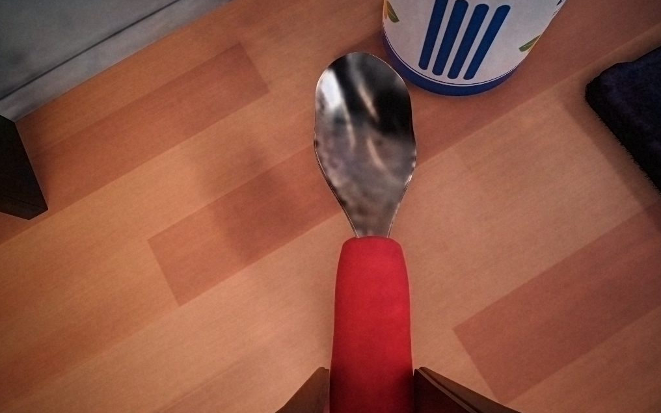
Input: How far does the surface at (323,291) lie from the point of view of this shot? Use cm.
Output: 15.8 cm.
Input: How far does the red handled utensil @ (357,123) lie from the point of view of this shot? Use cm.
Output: 12.3 cm.
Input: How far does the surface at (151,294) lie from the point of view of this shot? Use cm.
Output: 16.1 cm.
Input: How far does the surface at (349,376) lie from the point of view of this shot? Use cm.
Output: 9.9 cm.
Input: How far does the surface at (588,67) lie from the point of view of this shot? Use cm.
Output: 17.1 cm.
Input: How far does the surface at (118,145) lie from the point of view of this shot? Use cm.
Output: 17.6 cm.
